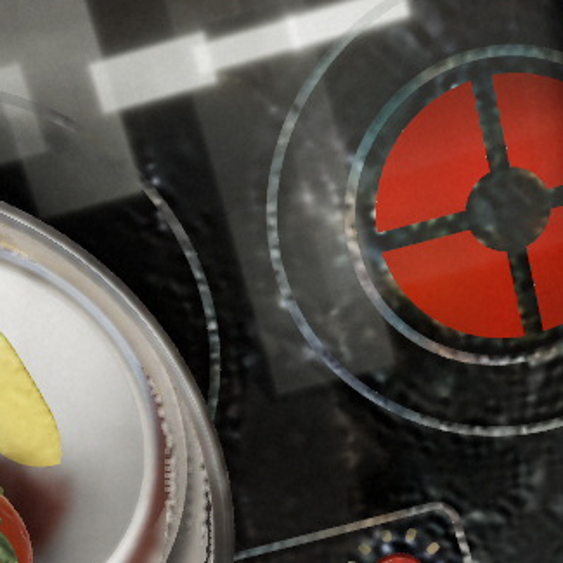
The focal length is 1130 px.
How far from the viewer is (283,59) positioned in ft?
0.70

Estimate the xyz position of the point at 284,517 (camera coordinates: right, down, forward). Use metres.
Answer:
(0.001, 0.049, 0.232)

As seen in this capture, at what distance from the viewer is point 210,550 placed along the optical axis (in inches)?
7.27

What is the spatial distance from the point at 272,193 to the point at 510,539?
8.7 cm

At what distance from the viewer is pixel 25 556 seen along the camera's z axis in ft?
0.66

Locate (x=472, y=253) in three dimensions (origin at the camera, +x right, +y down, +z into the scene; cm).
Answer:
(3.7, -0.5, 22.1)

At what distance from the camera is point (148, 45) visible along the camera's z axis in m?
0.21

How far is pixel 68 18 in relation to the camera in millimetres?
212

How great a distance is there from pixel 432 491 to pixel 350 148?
0.236ft

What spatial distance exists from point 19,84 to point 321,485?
0.10 metres

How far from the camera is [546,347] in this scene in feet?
0.74

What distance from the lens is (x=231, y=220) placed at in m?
0.22

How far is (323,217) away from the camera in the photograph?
22.0cm

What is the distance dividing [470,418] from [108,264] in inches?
3.10

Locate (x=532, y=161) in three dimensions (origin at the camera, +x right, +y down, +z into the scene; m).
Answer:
(0.048, -0.023, 0.218)

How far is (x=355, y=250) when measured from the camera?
221mm
